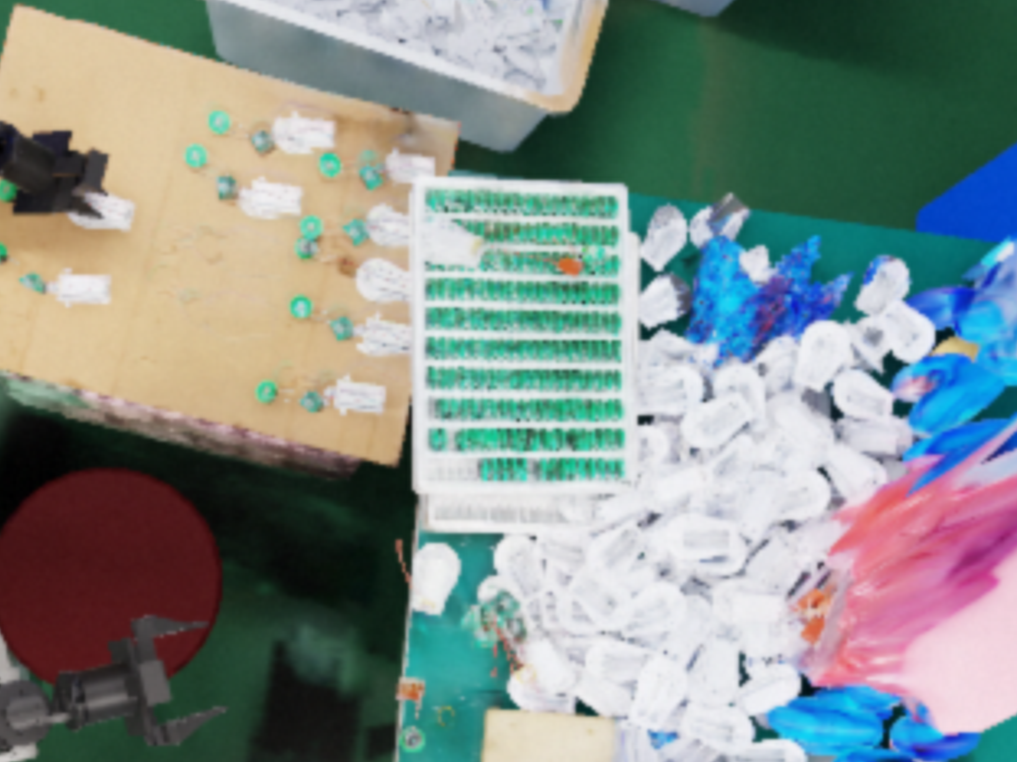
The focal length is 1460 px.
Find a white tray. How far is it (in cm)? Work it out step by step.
Position in the image: (462, 472)
Edge pixels: (521, 180), (521, 493)
Span in pixels = 493 - 180 = 313 px
Actual span: about 36.4 cm
Distance = focal length * actual span / span in pixels = 1460 * 36.4 / 313 = 169.8 cm
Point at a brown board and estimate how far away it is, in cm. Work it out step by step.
Position in the image: (207, 331)
Edge pixels: (161, 408), (246, 69)
Span in pixels = sqrt((246 - 161)^2 + (408 - 69)^2) = 349 px
Actual span: about 45.1 cm
Distance = focal length * actual span / span in pixels = 1460 * 45.1 / 349 = 188.7 cm
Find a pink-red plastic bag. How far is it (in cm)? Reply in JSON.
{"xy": [917, 606], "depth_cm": 158.3}
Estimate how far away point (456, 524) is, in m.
1.664
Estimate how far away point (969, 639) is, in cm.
160.2
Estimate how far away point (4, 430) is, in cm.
236.5
